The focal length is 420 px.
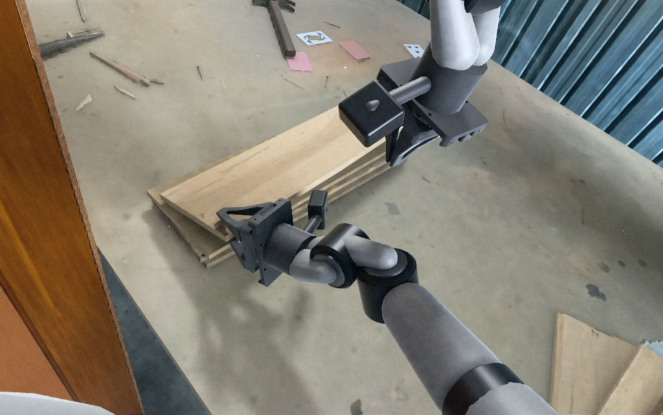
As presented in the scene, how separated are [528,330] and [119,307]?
1.20 metres

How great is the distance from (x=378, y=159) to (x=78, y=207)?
1.717ft

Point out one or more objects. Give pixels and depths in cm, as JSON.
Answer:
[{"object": "wooden splinter", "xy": [122, 69], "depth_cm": 86.3}, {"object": "dark grey tapered rod", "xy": [45, 48], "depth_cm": 83.0}, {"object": "light wooden plank", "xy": [333, 197], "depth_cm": 75.4}, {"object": "pink rectangular paper", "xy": [295, 61], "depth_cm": 105.1}]

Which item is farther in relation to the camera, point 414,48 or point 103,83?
point 414,48

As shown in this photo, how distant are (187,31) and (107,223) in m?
0.61

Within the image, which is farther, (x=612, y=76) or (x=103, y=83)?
(x=612, y=76)

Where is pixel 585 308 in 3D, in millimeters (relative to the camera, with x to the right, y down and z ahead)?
(440, 174, 733)

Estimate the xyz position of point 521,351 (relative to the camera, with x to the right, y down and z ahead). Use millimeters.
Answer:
(289, 218, 645)

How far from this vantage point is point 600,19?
1.29 m

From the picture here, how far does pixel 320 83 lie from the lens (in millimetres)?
1015

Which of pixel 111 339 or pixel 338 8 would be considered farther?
pixel 338 8

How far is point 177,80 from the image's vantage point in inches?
35.19

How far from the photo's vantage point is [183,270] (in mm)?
603

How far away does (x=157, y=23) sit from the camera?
3.363 feet

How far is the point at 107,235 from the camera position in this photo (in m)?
0.61

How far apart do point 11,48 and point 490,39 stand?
0.40 metres

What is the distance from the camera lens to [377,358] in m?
0.58

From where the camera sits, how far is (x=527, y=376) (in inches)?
24.34
